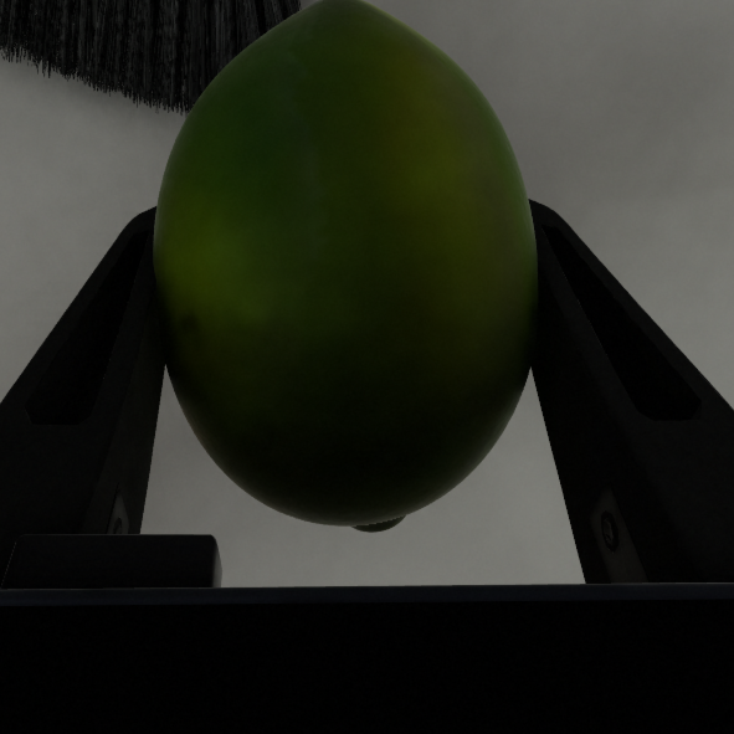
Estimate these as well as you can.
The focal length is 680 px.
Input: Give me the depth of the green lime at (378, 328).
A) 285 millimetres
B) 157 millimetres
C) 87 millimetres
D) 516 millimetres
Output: C)
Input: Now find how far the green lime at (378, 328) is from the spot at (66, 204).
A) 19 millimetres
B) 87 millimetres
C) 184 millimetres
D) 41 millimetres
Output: C)
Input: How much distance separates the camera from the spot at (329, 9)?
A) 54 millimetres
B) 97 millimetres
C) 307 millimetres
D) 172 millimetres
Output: B)
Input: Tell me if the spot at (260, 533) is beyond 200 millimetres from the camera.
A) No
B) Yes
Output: B)
